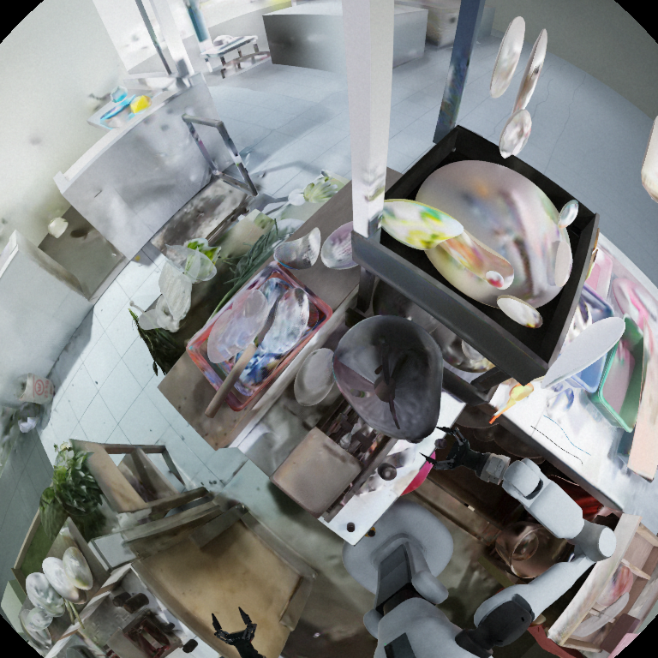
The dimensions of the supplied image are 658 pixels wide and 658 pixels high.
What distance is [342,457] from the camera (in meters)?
0.697

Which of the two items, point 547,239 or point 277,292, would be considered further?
point 277,292

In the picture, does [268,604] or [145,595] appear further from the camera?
[268,604]

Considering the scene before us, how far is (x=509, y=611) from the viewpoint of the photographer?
1.110 ft

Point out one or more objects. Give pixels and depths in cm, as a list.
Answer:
- large pinkish-grey ellipsoid (461, 200): 63.2 cm
- square slab (309, 478): 68.4 cm
- knife (238, 368): 74.9 cm
- red tray (272, 270): 88.0 cm

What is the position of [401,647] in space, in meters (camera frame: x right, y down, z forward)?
(0.166, 0.731, 0.393)

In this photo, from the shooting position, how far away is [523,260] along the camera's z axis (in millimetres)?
573

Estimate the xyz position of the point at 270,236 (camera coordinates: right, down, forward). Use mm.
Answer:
(-230, -365, 1125)

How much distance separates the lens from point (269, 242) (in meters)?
1.106

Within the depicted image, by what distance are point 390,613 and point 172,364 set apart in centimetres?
116.1

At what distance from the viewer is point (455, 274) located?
59.7 centimetres

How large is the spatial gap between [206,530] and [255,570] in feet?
1.060

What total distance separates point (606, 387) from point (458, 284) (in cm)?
92.7

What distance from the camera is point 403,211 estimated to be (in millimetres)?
549

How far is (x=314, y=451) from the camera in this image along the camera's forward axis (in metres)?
0.707

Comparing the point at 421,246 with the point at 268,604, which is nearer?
the point at 421,246

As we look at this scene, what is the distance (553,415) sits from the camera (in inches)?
31.98

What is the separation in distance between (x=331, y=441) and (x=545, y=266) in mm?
679
